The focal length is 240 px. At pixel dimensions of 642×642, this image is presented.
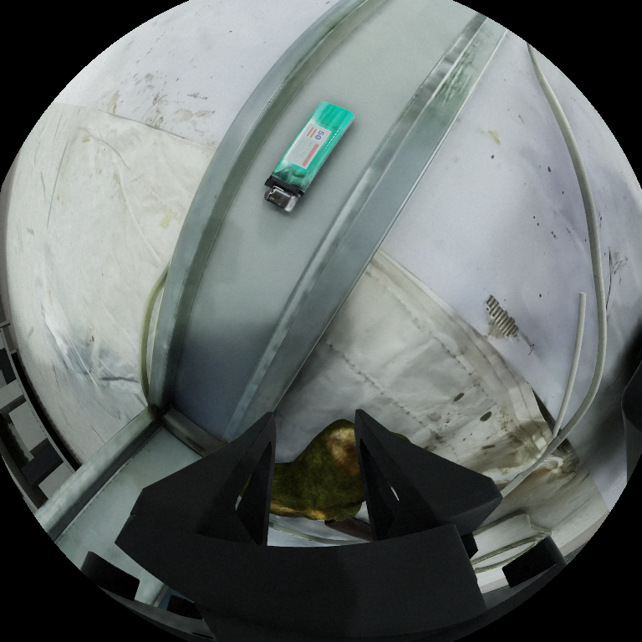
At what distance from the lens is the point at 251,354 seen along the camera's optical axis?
186 mm

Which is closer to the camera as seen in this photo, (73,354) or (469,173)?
(469,173)

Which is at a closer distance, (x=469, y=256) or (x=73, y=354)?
(x=469, y=256)

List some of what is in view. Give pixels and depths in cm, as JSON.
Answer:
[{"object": "green lighter", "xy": [326, 114], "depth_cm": 11.0}, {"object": "thin off-white rod", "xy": [574, 363], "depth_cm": 12.7}, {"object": "long thin strip", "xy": [509, 488], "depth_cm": 15.9}]

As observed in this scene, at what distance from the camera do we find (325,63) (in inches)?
4.05

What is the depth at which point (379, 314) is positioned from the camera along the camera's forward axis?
0.522ft

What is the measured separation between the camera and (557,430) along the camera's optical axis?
0.147m

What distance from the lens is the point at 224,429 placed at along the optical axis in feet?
0.735

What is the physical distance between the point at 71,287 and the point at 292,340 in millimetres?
398

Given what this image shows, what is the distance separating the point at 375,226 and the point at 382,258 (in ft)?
0.098

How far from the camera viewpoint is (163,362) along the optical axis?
0.610ft

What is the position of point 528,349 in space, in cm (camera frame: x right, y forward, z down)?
(16.8, 14.1, 2.3)

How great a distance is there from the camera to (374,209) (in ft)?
0.390

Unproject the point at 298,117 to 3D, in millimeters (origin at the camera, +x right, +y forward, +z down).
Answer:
(-15, 123, -141)

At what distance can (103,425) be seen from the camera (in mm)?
342

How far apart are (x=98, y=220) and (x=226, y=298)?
226 millimetres

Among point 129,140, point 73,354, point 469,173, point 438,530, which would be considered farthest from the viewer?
point 73,354

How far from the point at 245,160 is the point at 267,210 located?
0.133 ft
